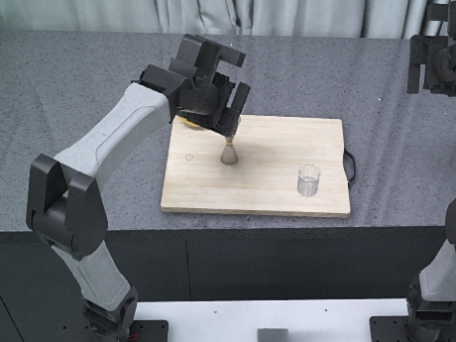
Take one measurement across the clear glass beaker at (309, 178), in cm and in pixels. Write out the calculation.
Actual size ~ 7.2 cm
Edges: (309, 162), (309, 198)
Apparent size = 198 - 162 = 36 px
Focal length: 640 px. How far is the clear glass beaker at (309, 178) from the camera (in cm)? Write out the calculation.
Distance from the camera = focal length * actual size / apparent size = 640 * 7.2 / 36 = 128.0 cm
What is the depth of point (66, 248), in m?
0.88
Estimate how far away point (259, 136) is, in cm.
140.2
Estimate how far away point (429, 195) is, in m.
1.36
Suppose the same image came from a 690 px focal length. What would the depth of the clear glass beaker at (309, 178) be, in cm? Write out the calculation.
Distance from the camera = focal length * actual size / apparent size = 690 * 7.2 / 36 = 138.0 cm
